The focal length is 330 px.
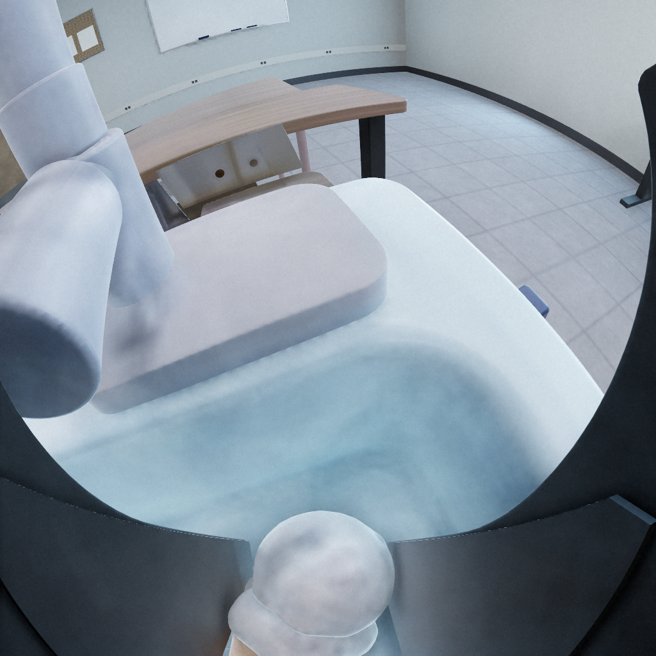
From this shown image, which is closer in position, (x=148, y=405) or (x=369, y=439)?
(x=148, y=405)

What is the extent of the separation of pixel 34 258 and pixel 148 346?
4.2cm

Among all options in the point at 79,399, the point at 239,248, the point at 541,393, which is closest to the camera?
the point at 79,399

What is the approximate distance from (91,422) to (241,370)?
44 mm

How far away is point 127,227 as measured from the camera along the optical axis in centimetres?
6.1

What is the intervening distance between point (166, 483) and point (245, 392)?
4.5 centimetres

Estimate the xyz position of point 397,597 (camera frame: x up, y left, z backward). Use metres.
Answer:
(-0.068, -0.017, -0.061)

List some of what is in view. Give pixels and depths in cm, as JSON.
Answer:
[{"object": "ice cream cone", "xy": [299, 574], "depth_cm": 5.6}]

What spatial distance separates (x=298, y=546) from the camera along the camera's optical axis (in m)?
0.062

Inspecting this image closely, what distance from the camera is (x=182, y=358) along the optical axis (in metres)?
0.062

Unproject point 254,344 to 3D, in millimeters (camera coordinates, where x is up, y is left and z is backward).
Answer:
(-3, 16, -68)

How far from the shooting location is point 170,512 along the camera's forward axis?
92mm

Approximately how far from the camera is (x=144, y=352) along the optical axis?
0.210 feet

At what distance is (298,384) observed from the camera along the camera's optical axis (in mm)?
75

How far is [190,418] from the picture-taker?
69 mm

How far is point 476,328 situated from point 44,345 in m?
0.080

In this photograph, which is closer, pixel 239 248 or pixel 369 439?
pixel 239 248

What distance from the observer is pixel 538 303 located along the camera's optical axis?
12.0 centimetres
